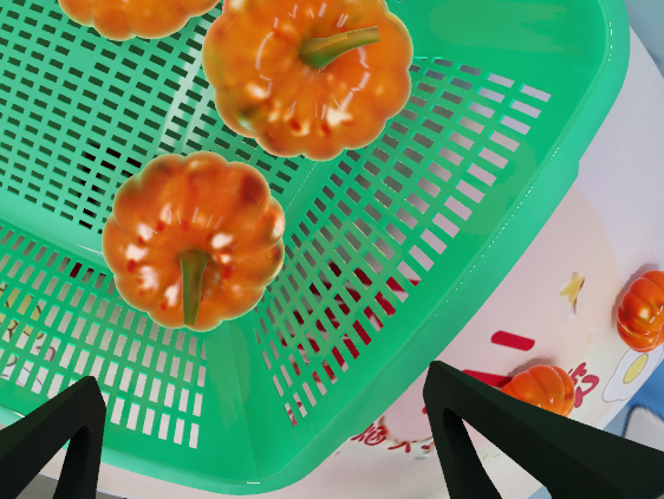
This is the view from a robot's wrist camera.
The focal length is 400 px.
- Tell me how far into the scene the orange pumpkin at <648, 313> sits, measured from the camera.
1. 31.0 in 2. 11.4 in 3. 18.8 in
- 2
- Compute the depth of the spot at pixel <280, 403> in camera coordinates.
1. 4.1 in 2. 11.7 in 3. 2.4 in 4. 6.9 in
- 4
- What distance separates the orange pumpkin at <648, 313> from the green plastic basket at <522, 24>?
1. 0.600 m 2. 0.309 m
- 2
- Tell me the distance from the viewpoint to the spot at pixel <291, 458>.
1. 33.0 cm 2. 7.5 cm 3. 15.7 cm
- 3
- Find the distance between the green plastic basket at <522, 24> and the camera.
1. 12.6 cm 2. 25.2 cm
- 1
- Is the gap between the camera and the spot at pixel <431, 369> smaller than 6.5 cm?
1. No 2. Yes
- 1
